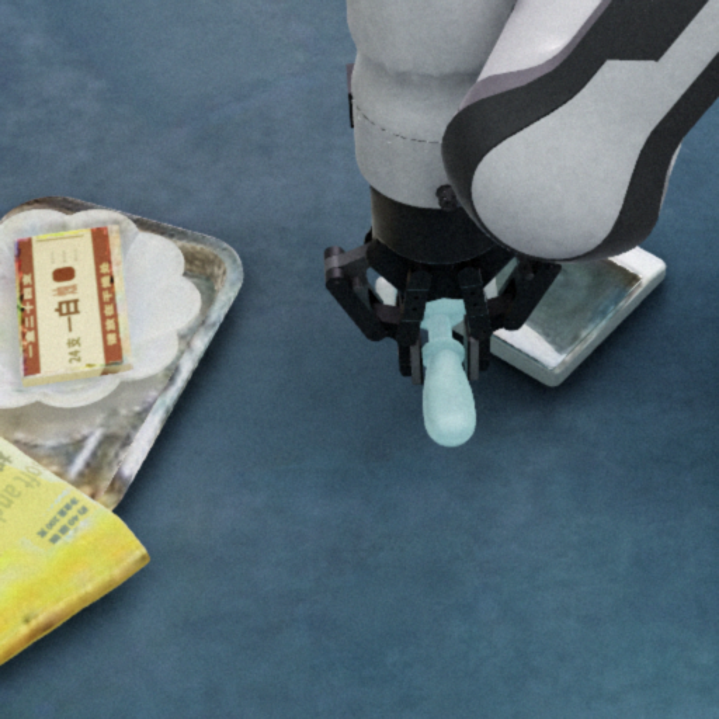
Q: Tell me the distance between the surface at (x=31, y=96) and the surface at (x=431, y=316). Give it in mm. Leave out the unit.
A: 415
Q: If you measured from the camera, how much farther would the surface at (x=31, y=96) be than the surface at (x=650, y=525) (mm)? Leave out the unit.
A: 268
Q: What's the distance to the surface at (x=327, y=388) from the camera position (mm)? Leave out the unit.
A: 1187
